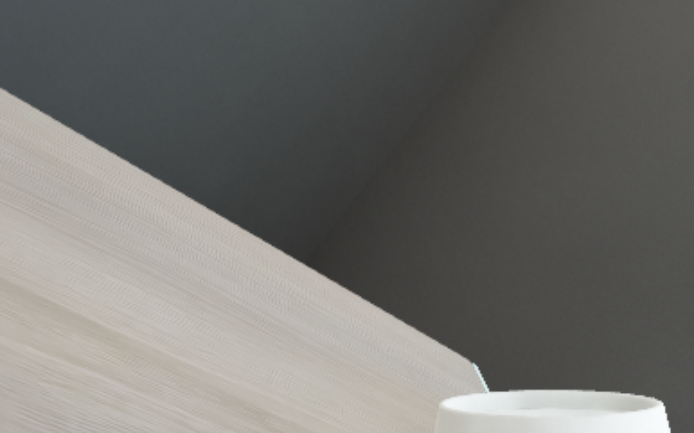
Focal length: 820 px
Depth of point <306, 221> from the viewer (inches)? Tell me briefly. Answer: Around 85 in.
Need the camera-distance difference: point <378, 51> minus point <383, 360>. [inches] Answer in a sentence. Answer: The gap is 62 in.
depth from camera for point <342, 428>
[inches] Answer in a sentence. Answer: Its depth is about 14 in.
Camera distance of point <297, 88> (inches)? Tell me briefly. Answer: Depth: 79 in.
